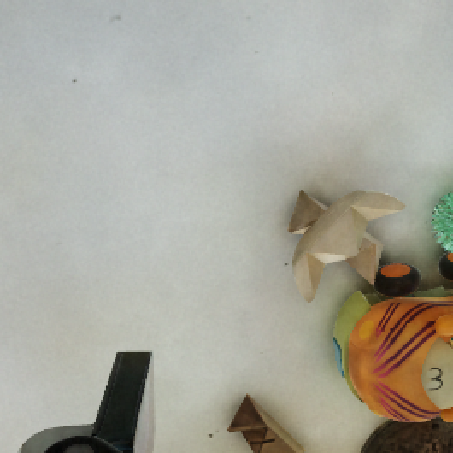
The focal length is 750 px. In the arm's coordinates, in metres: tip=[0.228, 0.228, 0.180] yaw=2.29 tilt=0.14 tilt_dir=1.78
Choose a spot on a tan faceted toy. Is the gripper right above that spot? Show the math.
Tan faceted toy: pixel (352, 212)
Spot straight below the gripper: (214, 122)
Error right in the picture ≈ 0.068 m
Error up in the picture ≈ -0.039 m
Picture right, in the arm's axes = (cos(yaw), sin(yaw)) = (cos(2.29), sin(2.29)) = (-0.659, 0.752)
Picture up, in the arm's axes = (-sin(yaw), cos(yaw)) = (-0.752, -0.659)
Move = error right × picture right + error up × picture up = 0.068 × (-0.659, 0.752) + (-0.039) × (-0.752, -0.659) = (-0.015, 0.077) m
New position = tip + move = (0.228, 0.228) + (-0.015, 0.077) = (0.213, 0.305) m
Length of the move = √((-0.015)² + 0.077²) = 0.078 m
Lined up (within 0.02 m)? 0.078 ≥ 0.02, so no
